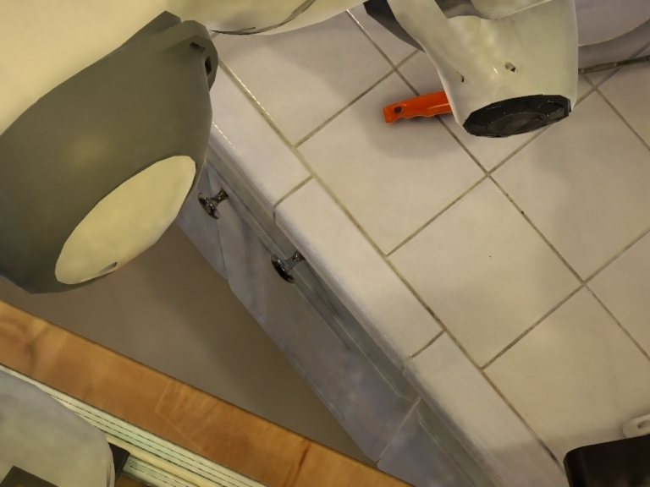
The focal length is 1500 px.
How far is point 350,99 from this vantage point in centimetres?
117.4

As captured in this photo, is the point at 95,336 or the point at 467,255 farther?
the point at 95,336

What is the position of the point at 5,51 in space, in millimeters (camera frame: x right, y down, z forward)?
(-113, -68, 532)

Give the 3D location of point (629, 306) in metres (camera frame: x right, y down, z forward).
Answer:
(0.231, 0.048, 1.141)

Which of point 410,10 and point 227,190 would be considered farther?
point 227,190

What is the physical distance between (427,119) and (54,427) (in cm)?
46.9

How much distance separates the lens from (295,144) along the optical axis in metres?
1.165

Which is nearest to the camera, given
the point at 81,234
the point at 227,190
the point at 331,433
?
the point at 81,234

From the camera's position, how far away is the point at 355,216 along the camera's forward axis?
1.152 metres

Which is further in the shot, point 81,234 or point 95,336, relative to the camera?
point 95,336

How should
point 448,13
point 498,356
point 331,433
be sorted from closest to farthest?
point 448,13 < point 498,356 < point 331,433

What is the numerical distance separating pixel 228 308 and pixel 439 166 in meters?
0.938

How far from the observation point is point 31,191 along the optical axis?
0.524 meters

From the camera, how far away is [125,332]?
2.051 metres

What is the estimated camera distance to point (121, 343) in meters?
2.048

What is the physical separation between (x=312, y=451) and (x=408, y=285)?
7.22 inches

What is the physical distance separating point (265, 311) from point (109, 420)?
0.617 meters

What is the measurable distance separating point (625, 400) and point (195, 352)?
1.007 m

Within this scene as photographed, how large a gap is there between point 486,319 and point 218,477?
0.248 meters

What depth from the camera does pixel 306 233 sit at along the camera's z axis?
3.764 ft

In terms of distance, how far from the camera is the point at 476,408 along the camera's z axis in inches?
44.08

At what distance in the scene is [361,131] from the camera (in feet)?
3.831

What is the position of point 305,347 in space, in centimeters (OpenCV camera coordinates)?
(-2.2, 11.8, 169.7)
